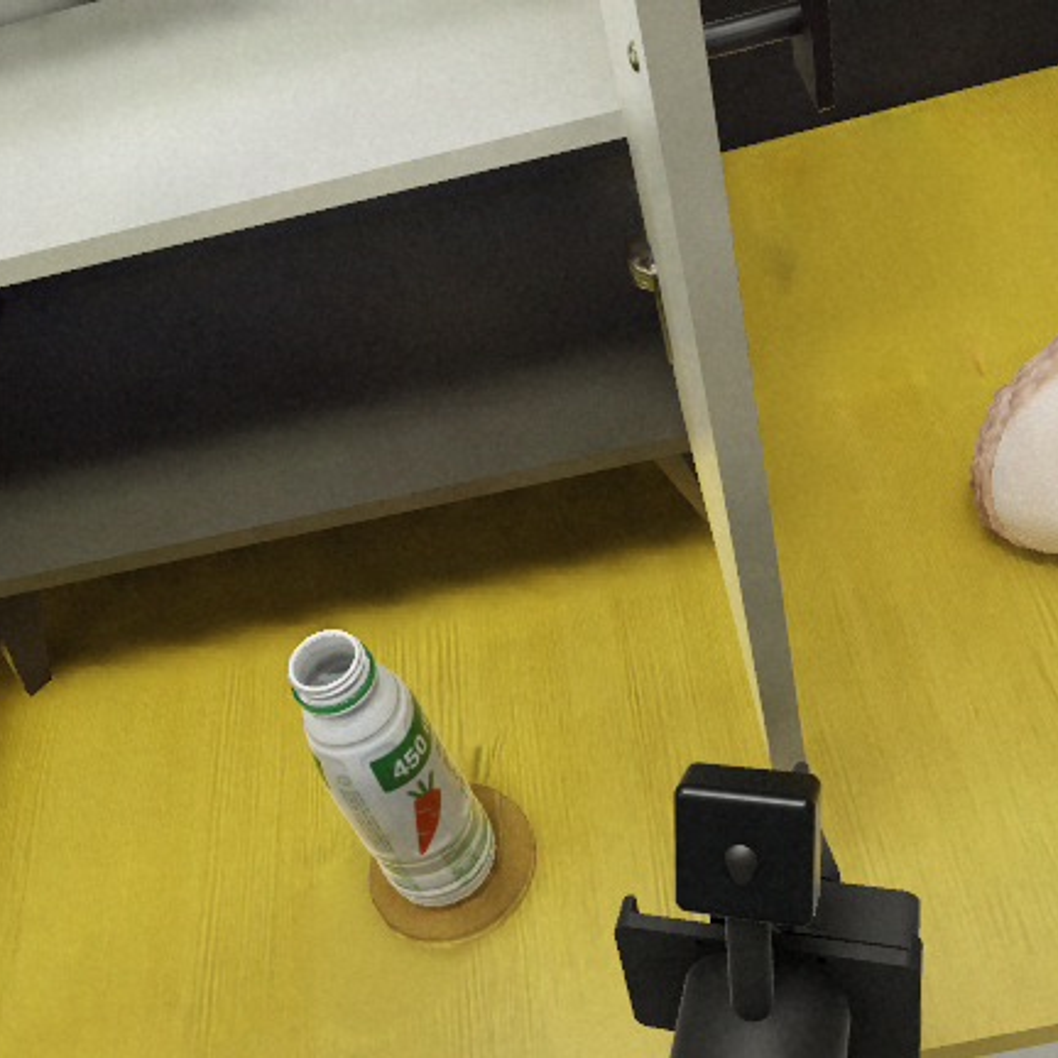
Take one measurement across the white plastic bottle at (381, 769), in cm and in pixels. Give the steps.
Real size ≈ 5.9 cm
Edge pixels: (333, 798), (438, 736)
Apparent size = √((438 − 333)² + (798 − 736)²) = 122 px
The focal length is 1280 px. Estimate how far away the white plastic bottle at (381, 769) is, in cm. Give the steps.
Distance = focal length × real size ÷ apparent size = 1280 × 5.9 ÷ 122 = 61.9 cm
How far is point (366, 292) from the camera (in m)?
0.886
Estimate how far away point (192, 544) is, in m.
0.765
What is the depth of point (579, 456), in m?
0.735
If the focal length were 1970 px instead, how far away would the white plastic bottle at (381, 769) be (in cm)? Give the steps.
Distance = focal length × real size ÷ apparent size = 1970 × 5.9 ÷ 122 = 95.3 cm
